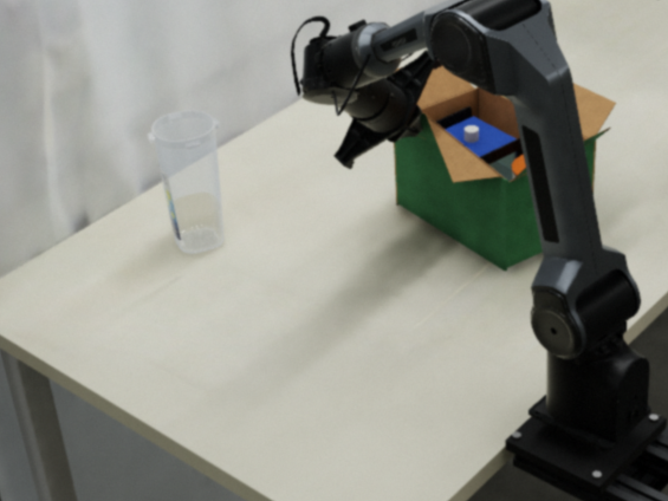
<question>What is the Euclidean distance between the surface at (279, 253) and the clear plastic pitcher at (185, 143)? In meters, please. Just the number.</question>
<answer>0.20</answer>
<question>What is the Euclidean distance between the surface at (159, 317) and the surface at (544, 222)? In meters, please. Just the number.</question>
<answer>0.55</answer>
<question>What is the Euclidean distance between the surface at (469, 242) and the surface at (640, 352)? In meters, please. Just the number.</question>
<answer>1.11</answer>
